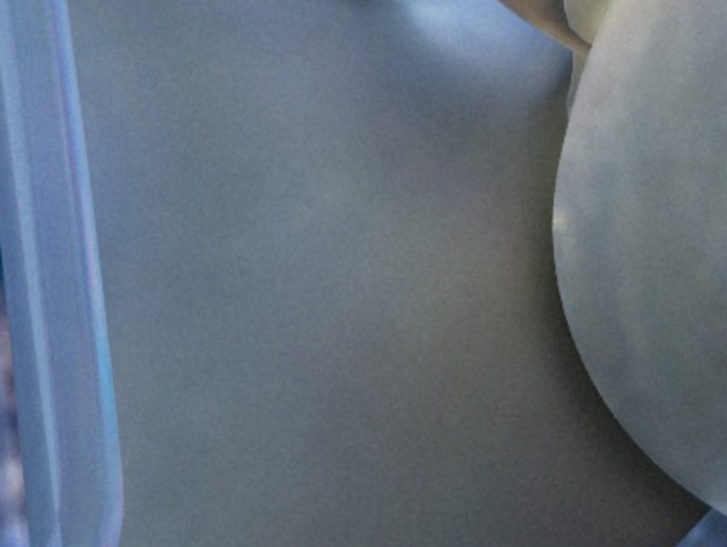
<question>I want the one farther from the camera, point [607, 105] or point [713, 533].</question>
<answer>Point [713, 533]</answer>
<question>Of point [605, 284] and point [717, 257], which is a longer way from the camera?</question>
<answer>Point [605, 284]</answer>
<question>Estimate depth: point [708, 386].</question>
<answer>21.7 inches</answer>
<question>Along the viewing direction, how far away is point [573, 215]?</question>
<answer>23.5 inches</answer>
